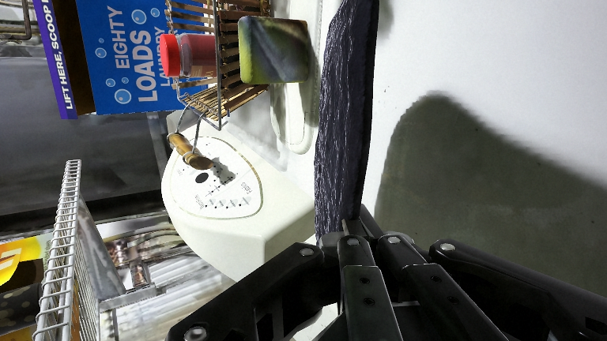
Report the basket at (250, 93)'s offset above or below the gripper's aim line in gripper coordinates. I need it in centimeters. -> Up: 3.8 cm
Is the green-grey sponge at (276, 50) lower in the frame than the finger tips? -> No
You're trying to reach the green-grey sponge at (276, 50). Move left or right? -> Left
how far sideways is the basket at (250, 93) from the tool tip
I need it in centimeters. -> Left: 8.1 cm
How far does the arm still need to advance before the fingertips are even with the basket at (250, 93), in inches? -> Around 12.7 in
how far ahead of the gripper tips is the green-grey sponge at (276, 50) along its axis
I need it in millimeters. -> Around 237 mm
